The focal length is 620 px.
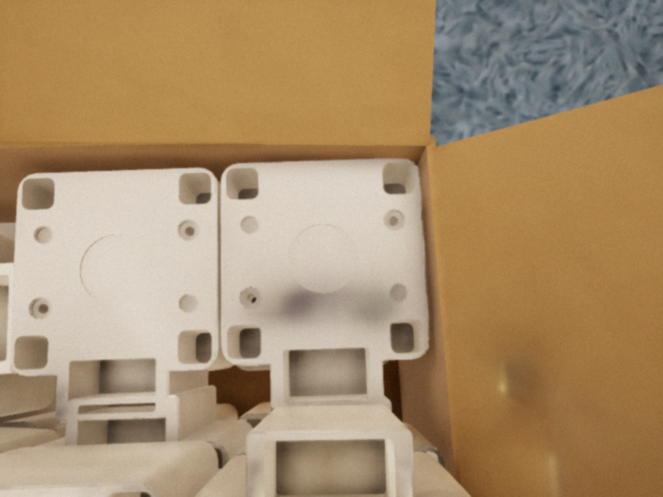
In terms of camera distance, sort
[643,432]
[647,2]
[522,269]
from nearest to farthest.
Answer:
[643,432] → [522,269] → [647,2]

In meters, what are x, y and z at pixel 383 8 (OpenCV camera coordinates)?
(0.012, -0.057, 0.147)

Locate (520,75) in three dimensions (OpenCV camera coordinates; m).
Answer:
(0.173, -0.159, 0.573)

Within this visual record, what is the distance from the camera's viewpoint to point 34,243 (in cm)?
18.7

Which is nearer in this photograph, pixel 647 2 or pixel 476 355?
pixel 476 355

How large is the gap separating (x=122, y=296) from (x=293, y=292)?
51 millimetres

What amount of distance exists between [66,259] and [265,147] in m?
0.07

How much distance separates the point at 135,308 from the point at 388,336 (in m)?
0.07

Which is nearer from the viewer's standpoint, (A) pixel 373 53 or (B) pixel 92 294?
(A) pixel 373 53

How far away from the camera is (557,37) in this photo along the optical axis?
577mm

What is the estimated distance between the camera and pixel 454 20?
58.1 centimetres

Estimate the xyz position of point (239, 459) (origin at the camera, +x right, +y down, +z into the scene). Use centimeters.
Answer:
(-2.5, 5.7, 16.9)

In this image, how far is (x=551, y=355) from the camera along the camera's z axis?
0.15m

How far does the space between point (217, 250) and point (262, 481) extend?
8.3 cm

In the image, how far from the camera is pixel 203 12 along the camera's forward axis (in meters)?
0.15

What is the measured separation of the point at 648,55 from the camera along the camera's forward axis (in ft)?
1.89

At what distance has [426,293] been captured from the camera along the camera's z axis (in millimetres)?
184

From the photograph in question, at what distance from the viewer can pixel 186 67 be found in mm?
161

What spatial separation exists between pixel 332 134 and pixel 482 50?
1.469ft

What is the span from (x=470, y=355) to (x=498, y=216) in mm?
38

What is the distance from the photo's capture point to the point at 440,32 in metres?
0.58

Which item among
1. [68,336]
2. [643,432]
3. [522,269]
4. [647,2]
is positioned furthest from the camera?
[647,2]

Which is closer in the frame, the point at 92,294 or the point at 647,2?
the point at 92,294
